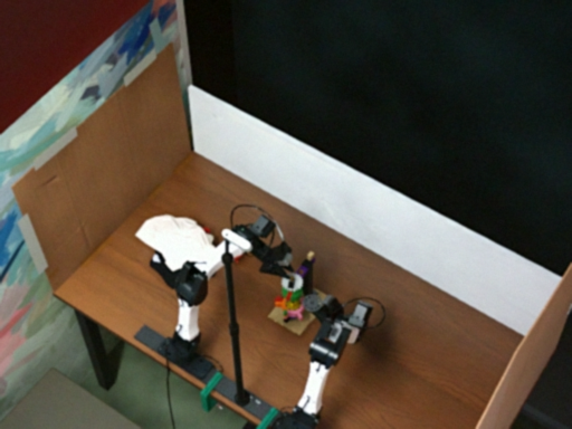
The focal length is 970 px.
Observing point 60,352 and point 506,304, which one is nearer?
point 506,304

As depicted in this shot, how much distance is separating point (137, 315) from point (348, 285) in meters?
0.777

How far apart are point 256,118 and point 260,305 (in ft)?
2.269

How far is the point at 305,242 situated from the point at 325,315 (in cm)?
45.8

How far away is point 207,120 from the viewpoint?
12.458ft

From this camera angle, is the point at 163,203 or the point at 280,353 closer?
the point at 280,353

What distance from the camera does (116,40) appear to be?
3255 millimetres

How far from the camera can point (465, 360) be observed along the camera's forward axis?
3.409m

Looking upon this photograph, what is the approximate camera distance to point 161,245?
3.625 meters

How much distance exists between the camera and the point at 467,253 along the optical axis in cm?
335.2

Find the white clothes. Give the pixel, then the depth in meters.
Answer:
(169,238), 3.629 meters

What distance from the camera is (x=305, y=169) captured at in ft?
11.848

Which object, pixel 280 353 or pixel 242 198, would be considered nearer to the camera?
pixel 280 353

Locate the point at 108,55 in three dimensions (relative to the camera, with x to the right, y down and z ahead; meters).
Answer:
(-0.592, -0.533, 3.256)

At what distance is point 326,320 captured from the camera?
3.037 metres

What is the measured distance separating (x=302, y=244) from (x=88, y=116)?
0.949 meters

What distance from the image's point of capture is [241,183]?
12.805 feet

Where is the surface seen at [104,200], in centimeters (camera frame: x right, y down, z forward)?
(-67.3, -5.2, 360.8)
